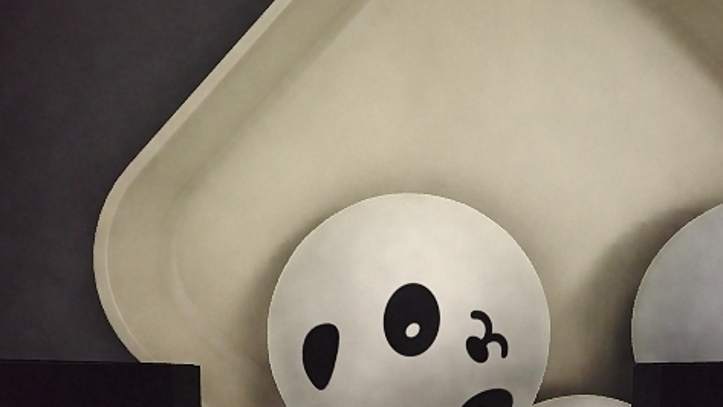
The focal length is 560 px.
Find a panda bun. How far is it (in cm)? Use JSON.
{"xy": [448, 375], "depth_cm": 11.0}
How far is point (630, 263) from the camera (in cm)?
15.4
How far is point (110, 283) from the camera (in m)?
0.141
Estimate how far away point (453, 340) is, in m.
0.110
